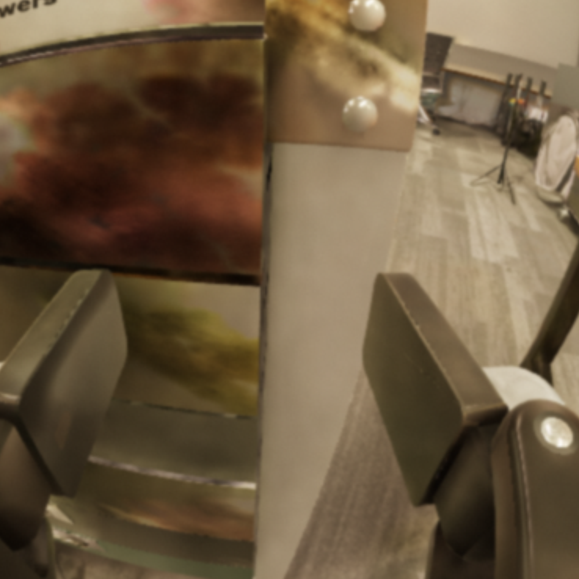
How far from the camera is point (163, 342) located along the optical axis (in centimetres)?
14.9

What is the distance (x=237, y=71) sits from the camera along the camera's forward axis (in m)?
0.089

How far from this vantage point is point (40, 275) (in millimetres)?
131

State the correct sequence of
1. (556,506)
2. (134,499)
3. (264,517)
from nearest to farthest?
(556,506)
(134,499)
(264,517)

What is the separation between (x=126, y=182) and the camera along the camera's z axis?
10.8 centimetres

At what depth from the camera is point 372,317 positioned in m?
0.076

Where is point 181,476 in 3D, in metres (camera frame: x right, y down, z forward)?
(-0.067, 0.123, 0.228)

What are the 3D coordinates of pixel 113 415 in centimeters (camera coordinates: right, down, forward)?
(-9.2, 6.9, 18.7)

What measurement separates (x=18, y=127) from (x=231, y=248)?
82mm

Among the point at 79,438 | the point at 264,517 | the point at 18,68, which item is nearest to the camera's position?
the point at 79,438

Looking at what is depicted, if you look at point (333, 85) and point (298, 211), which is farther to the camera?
point (298, 211)

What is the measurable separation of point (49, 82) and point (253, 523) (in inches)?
12.28

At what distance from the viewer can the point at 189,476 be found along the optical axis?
0.750 ft

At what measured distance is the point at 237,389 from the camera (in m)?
0.165

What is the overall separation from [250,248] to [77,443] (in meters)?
0.082

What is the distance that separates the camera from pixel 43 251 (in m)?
0.124

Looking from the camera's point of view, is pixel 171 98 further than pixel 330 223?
No

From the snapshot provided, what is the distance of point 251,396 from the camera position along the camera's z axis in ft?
0.550

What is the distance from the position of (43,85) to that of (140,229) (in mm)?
57

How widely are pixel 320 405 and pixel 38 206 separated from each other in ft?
0.502

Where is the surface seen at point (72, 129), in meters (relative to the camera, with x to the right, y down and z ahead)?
(-0.065, -0.047, 0.097)

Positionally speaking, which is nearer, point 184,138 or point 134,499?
point 184,138

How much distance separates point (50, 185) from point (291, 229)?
83 millimetres
